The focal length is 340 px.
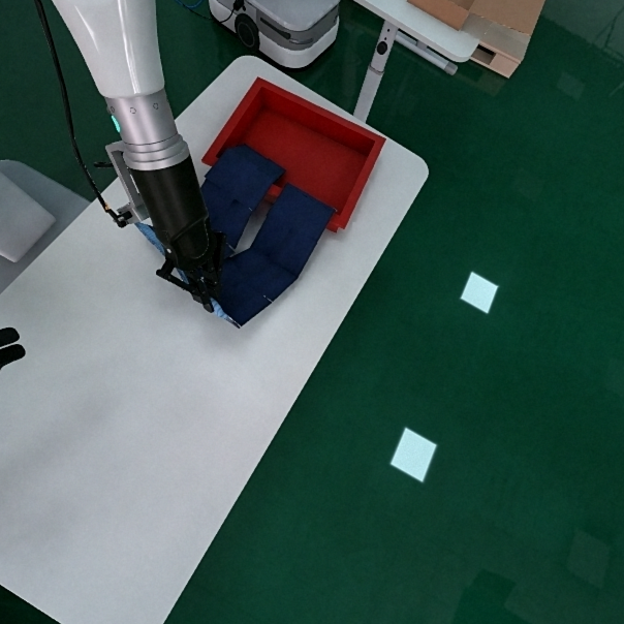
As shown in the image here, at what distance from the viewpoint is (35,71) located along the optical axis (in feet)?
5.372

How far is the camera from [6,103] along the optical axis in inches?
61.88

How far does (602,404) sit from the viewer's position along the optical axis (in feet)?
5.269

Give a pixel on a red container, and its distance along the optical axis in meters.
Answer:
(340, 146), 0.873 meters

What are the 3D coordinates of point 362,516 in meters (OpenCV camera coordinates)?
(0.197, 0.798, 1.328)

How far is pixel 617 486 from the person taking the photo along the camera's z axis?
1509mm

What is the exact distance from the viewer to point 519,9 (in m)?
1.017

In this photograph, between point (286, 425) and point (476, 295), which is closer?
point (286, 425)

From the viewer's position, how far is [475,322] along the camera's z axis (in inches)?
63.89

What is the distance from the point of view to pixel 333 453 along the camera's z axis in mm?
1374

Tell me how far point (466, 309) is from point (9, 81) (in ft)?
7.932

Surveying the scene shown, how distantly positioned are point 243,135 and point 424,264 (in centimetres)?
111.8

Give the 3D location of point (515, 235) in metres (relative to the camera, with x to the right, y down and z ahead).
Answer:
(1.083, -0.410, 1.795)

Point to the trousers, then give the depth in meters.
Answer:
[295,238], 0.741 meters

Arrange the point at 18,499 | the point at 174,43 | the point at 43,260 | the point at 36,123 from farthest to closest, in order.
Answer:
1. the point at 174,43
2. the point at 36,123
3. the point at 43,260
4. the point at 18,499

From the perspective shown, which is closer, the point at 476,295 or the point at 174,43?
the point at 476,295

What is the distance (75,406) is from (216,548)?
35.75 inches

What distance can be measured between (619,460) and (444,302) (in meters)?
1.062

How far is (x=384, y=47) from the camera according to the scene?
48.88 inches
